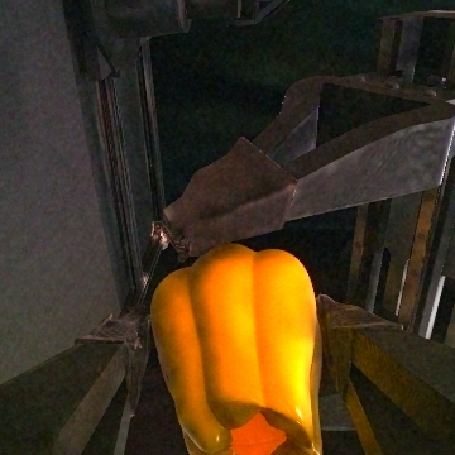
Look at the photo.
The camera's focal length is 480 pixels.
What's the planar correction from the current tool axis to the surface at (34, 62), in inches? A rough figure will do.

6 inches to the left; 1 inch up

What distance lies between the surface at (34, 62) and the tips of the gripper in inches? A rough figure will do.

about 13 inches

